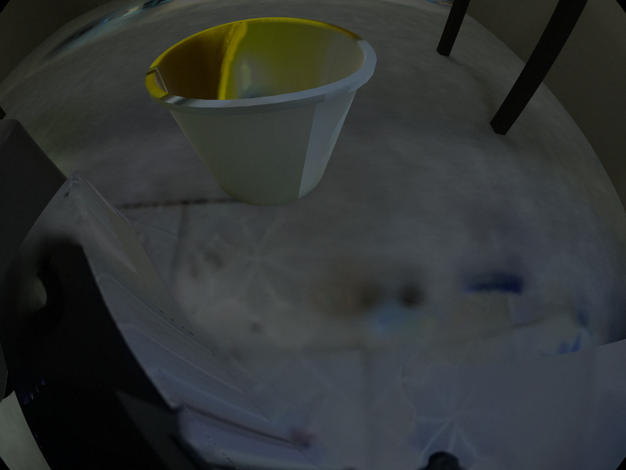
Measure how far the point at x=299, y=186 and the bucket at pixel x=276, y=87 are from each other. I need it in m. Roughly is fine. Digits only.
0.22
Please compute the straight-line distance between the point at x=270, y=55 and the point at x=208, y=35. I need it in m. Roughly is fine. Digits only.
0.12
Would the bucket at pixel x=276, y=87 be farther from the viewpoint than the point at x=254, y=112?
yes
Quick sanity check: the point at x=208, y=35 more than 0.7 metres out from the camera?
no
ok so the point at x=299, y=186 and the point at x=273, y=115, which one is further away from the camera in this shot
point at x=299, y=186
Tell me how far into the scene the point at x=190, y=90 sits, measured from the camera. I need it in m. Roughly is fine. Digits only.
0.35
